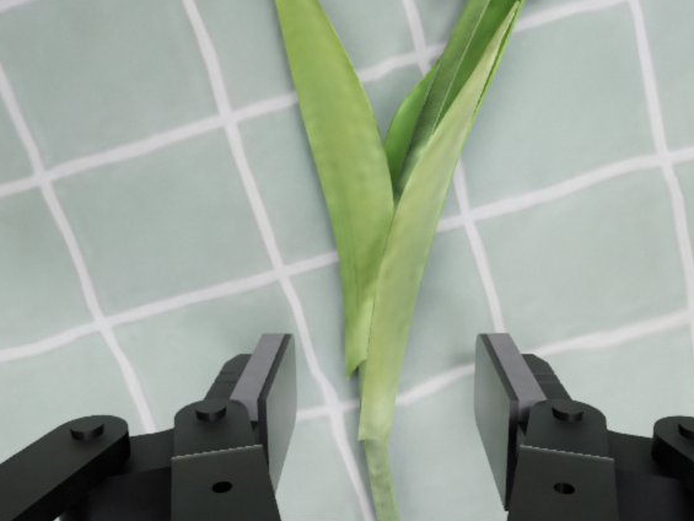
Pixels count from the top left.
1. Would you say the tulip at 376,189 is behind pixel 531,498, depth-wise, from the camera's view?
Yes
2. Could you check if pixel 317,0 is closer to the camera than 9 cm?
No
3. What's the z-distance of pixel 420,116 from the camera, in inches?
5.7 in
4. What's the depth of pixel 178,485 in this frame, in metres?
0.085 m
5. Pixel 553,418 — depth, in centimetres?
11.0 cm
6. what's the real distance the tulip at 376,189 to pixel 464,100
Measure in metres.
0.027 m
